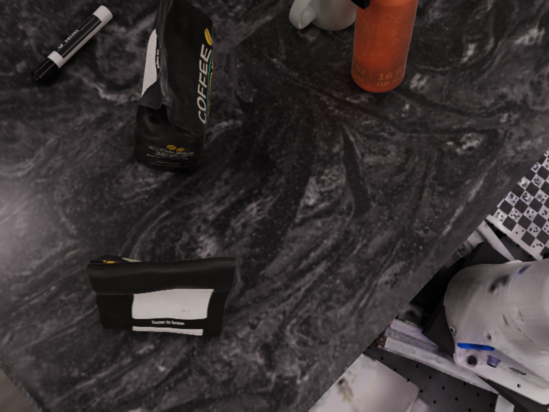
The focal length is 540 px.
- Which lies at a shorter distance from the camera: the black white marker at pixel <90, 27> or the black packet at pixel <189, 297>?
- the black packet
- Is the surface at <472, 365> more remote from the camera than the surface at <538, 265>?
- yep
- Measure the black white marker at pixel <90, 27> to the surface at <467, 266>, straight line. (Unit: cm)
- 62.0 centimeters
